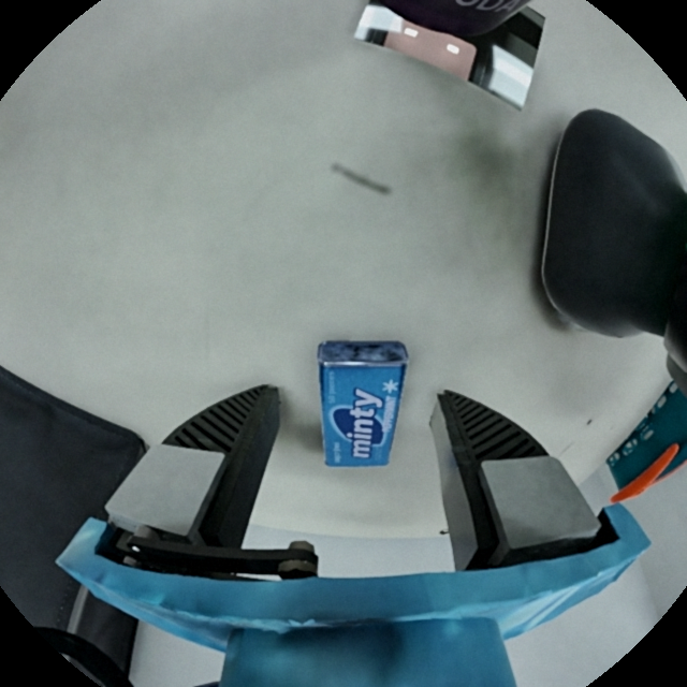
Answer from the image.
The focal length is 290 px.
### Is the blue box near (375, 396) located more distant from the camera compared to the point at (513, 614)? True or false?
true

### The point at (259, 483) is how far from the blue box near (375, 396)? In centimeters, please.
6.3

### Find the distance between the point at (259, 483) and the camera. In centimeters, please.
9.9

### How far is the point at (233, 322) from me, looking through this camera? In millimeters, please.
127

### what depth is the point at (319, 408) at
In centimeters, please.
15.7

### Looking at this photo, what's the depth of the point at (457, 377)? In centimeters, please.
14.6

